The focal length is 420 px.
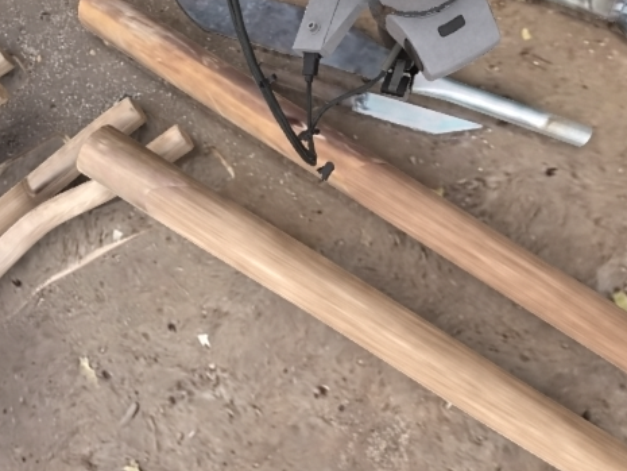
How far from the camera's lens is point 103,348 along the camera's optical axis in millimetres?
598

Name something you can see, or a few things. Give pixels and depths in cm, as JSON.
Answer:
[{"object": "long wooden pole", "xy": [154, 50], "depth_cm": 50.6}]

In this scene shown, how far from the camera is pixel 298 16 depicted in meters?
0.570

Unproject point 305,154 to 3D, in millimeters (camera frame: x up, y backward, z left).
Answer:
(71, -348, 16)

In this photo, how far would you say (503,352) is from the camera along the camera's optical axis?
618 millimetres

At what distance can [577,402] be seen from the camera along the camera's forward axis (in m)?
0.625

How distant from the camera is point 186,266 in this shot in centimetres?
59.4

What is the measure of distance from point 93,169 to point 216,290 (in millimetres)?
240

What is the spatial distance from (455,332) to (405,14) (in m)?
0.424

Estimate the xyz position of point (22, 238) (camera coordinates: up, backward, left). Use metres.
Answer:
(0.000, -0.528, 0.415)

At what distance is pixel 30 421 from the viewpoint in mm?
602

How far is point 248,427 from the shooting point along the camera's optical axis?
61.3 cm

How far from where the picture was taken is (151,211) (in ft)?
1.556
